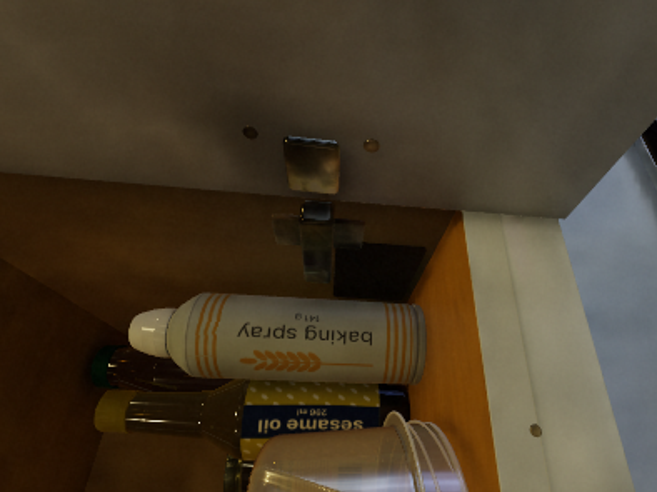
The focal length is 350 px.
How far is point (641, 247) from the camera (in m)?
0.58
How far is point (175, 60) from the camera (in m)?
0.11
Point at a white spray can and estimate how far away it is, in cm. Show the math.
Location: (344, 347)
Opposite edges: (128, 332), (426, 343)
Apparent size = √((426 - 128)² + (343 - 332)²) = 298 px
Actual size ≈ 18.9 cm
Distance = focal length · actual size / apparent size = 350 · 18.9 / 298 = 22.2 cm
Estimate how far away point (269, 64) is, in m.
0.11
